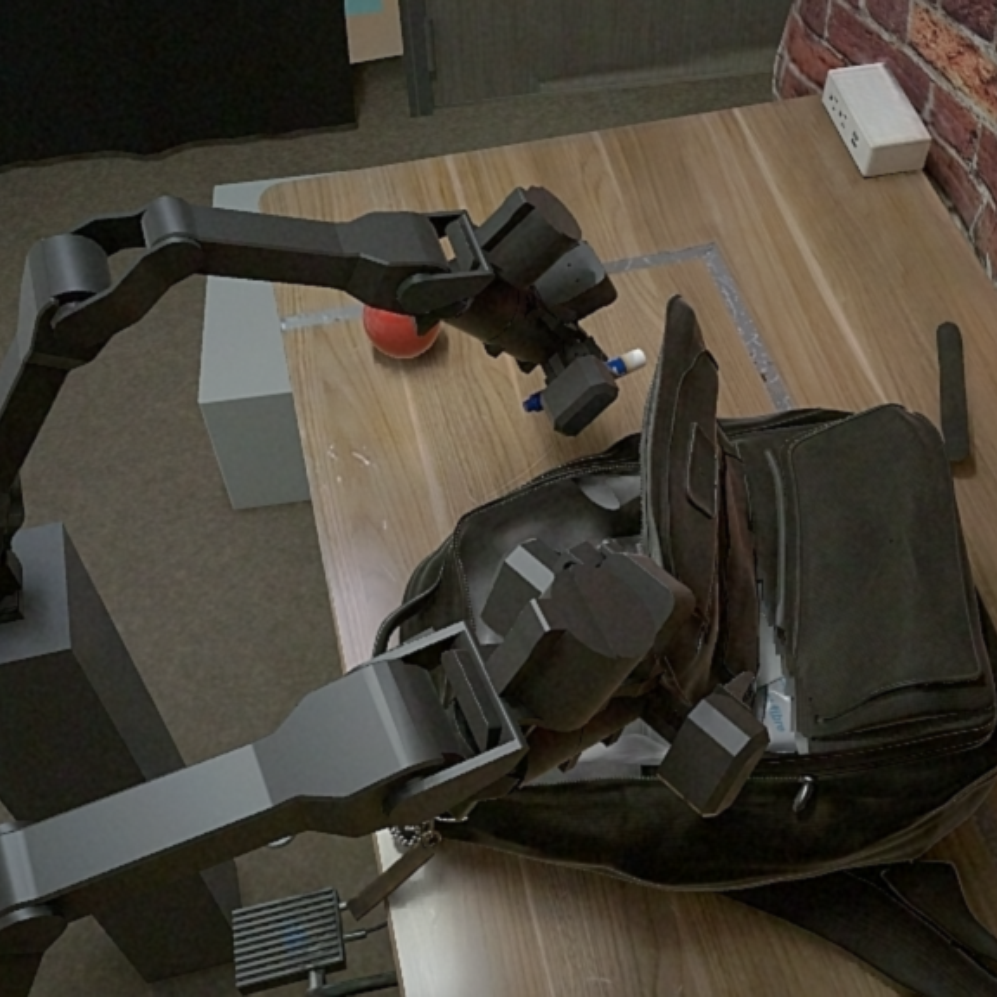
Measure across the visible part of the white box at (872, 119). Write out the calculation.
Physical span ≈ 8.2 cm
Opposite edges: (841, 137), (909, 100)
Apparent span = √((909 − 841)² + (137 − 100)²) = 77 px
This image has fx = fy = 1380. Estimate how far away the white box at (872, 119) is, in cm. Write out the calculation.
Distance = focal length × physical span ÷ apparent span = 1380 × 8.2 ÷ 77 = 147.0 cm
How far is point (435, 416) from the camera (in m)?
1.354
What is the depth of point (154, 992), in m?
1.889
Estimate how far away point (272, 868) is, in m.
1.989
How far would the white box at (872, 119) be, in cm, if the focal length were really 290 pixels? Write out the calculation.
Distance = focal length × physical span ÷ apparent span = 290 × 8.2 ÷ 77 = 30.9 cm
